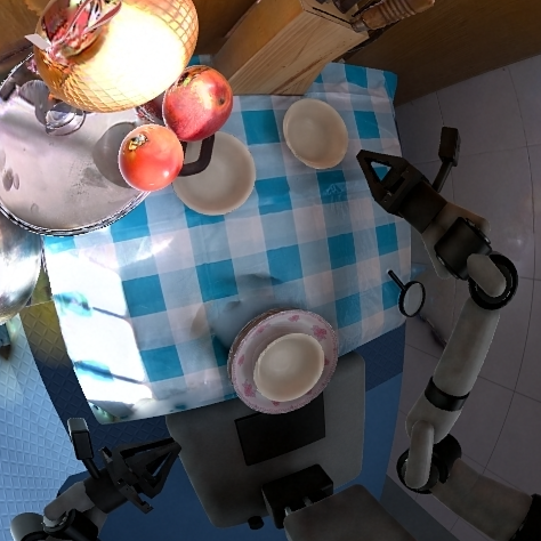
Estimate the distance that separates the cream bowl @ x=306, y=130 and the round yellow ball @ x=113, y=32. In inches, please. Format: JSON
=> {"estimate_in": 13.8}
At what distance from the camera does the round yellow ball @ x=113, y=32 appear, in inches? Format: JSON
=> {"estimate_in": 5.3}
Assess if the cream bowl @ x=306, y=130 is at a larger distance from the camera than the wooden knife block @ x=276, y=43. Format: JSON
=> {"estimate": true}
